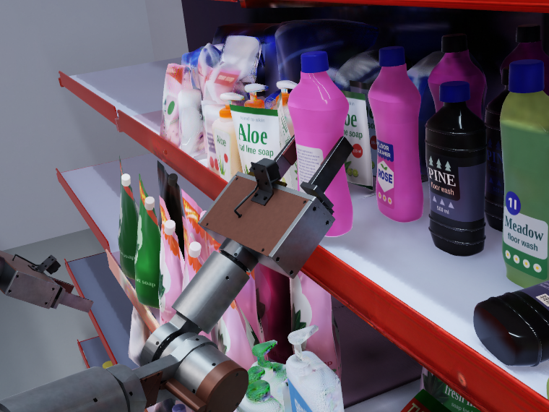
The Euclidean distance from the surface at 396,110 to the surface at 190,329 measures 0.356 metres.
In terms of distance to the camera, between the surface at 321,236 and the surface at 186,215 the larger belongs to the surface at 186,215.
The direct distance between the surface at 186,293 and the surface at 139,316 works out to 0.913 metres.
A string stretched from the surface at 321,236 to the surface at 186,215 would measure 0.613 metres.
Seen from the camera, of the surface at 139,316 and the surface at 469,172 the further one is the surface at 139,316.
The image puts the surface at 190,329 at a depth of 0.781 metres.
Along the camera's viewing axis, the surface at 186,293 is 0.778 metres out.
